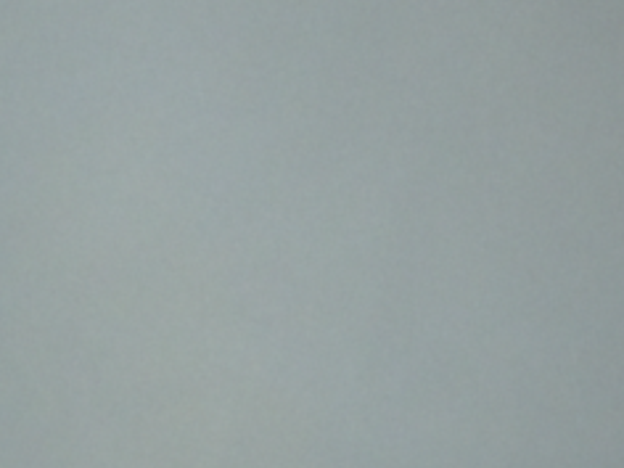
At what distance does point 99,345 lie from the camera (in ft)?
0.39

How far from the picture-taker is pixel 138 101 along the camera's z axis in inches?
4.39

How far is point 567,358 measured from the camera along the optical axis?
13.3 cm

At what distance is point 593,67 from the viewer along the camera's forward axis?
121mm

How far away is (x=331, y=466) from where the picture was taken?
131 mm

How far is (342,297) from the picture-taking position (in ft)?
0.41

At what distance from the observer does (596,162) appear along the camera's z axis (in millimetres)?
125

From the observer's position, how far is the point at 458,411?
0.433 ft
